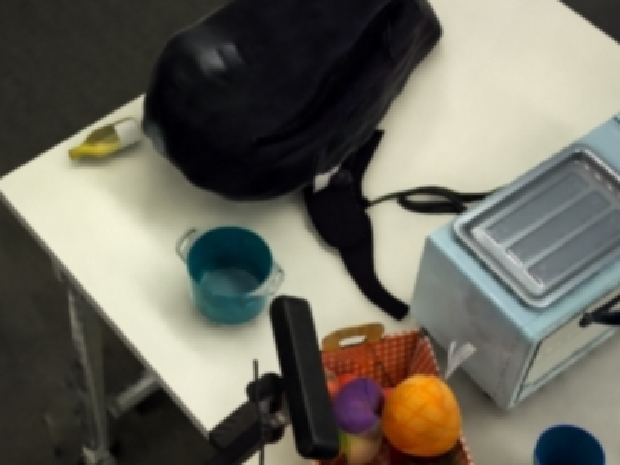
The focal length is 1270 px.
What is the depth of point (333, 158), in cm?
178.1
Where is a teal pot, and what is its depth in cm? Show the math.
Position in the image: (243, 257)
Edge pixels: (219, 227), (248, 320)
Span in the image = sqrt((248 - 219)^2 + (320 - 227)^2) = 97 px
True span ≈ 13.0 cm
Distance from the camera = focal length * true span / span in the image = 1270 * 13.0 / 97 = 170.2 cm
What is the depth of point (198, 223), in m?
1.804
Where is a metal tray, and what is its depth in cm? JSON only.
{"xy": [547, 223], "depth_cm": 153.6}
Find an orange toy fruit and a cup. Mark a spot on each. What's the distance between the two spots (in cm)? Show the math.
Orange toy fruit: pixel (425, 421), depth ≈ 143.2 cm
Cup: pixel (582, 459), depth ≈ 150.9 cm
Gap across the image ≈ 21.0 cm
Depth gap = 150.9 - 143.2 = 7.7 cm
Distance = sqrt(gap across the image^2 + depth gap^2) = sqrt(21.0^2 + 7.7^2) = 22.4 cm
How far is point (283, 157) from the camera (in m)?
1.694
